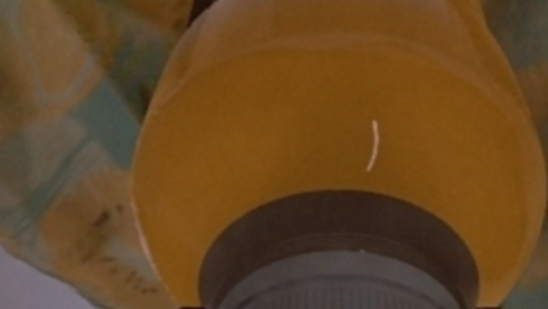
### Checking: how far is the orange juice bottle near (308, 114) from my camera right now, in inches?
4.2

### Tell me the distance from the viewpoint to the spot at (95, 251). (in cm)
20.3

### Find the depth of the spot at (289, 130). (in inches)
4.2

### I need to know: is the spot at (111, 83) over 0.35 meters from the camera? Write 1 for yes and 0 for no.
0

